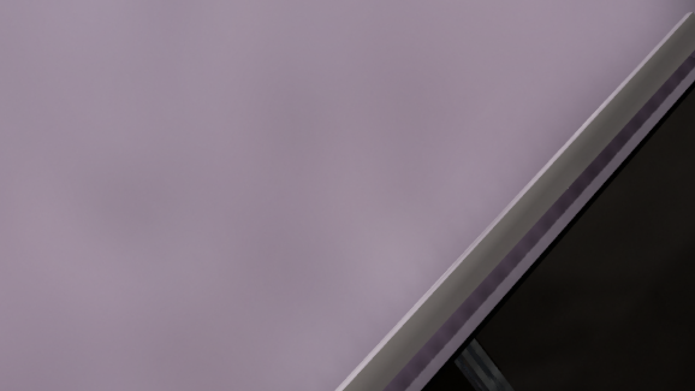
Operator: How far away from the viewer does the spot at pixel 616,132 sit?
Robot: 3.11 m
Operator: Between the spot at pixel 475,131 and the spot at pixel 55,255, what's the distance?
Robot: 0.48 m
Operator: Where along the depth axis is the spot at pixel 316,254, counting from the camera?
Robot: 2.92 m
Operator: Let me know the depth of the spot at pixel 475,131.
Robot: 3.03 m
